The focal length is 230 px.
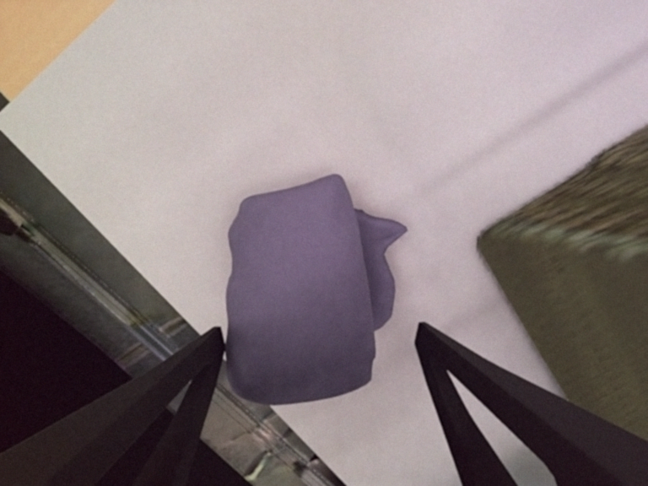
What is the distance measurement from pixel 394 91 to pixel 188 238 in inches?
5.91

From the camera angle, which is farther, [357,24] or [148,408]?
[357,24]

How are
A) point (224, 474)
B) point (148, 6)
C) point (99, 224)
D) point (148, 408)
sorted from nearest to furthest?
point (148, 408), point (148, 6), point (99, 224), point (224, 474)

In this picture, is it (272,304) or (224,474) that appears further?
(224,474)

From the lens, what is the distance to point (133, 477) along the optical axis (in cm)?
69.5

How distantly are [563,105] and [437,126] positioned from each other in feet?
0.240

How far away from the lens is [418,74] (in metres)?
0.125

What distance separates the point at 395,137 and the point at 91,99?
17.0cm

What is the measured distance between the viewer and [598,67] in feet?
0.416

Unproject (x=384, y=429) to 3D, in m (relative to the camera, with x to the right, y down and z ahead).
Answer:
(0.049, 0.151, 0.183)

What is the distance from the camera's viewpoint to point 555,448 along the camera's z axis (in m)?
0.047

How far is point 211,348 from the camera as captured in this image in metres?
0.092

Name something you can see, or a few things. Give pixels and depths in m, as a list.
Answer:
- purple folded cloth (316,246): 0.093 m

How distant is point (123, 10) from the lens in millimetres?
115

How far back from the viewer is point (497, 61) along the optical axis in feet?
0.409

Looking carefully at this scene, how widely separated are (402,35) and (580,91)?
0.108 meters

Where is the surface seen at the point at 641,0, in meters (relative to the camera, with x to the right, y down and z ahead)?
(0.168, -0.129, 0.120)

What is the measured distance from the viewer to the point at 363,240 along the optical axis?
0.130 meters
